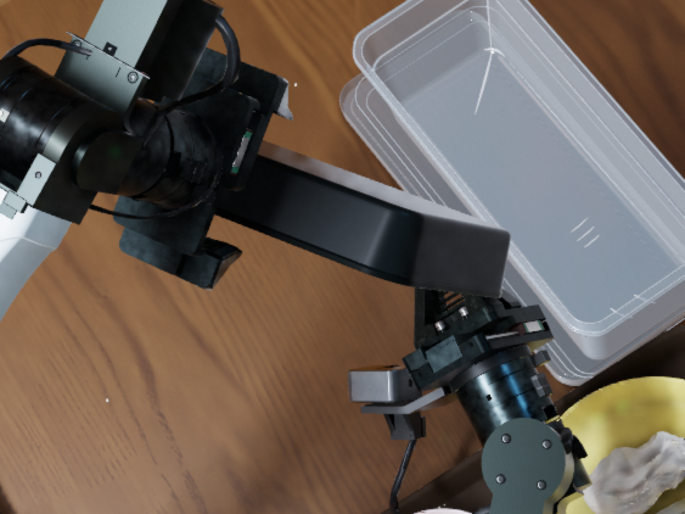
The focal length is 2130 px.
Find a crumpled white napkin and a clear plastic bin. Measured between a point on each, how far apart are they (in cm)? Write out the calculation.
Crumpled white napkin: pixel (616, 487), depth ≈ 154.0 cm
Clear plastic bin: pixel (546, 146), depth ≈ 168.9 cm
Offset in the image plane ≈ 25.8 cm
Depth offset = 168.9 − 154.0 = 14.9 cm
Total distance = √(offset in the image plane² + depth offset²) = √(25.8² + 14.9²) = 29.8 cm
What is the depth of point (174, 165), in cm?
124.0
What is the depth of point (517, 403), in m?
1.433
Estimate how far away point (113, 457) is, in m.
1.651
